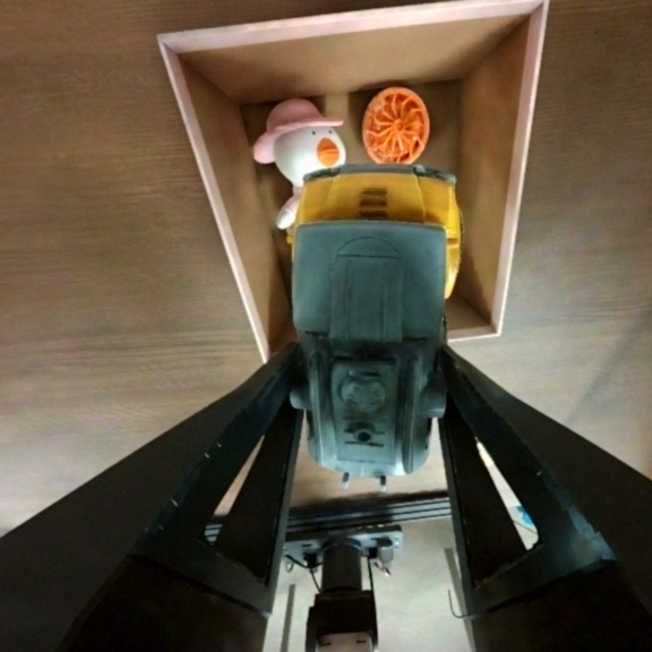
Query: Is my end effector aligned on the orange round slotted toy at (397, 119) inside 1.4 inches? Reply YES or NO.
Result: NO
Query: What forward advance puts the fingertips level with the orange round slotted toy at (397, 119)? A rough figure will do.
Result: roughly 7 inches
